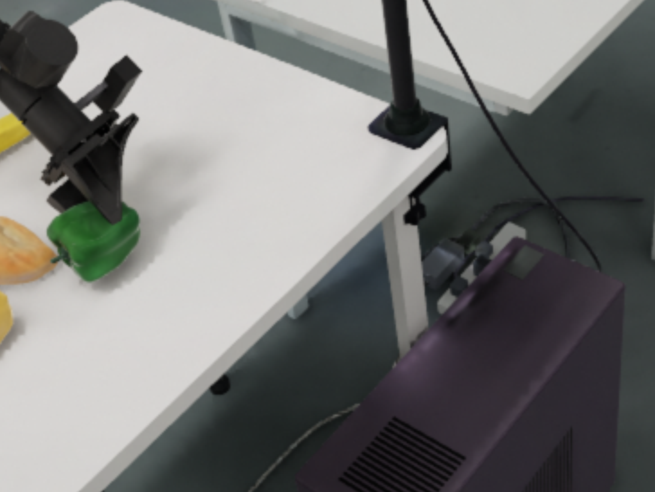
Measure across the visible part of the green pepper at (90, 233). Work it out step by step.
Actual size ≈ 8.0 cm
Opposite edges: (66, 210), (120, 263)
Apparent size = √((120 − 66)² + (263 − 210)²) = 76 px
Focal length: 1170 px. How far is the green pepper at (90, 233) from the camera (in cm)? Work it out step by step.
Depth = focal length × actual size / apparent size = 1170 × 8.0 / 76 = 123.2 cm
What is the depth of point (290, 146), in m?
1.382
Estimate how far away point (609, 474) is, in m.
1.850
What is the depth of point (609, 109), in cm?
261.7
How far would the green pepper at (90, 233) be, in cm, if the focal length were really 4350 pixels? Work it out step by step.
Depth = focal length × actual size / apparent size = 4350 × 8.0 / 76 = 457.9 cm
